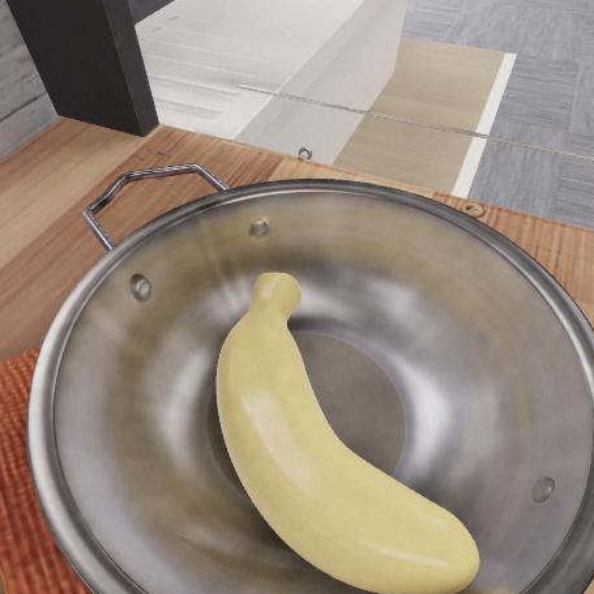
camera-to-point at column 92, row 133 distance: 0.188 m
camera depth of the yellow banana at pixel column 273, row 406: 0.072 m
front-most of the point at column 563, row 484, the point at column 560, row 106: the point at column 563, row 484
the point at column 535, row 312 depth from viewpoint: 0.083 m
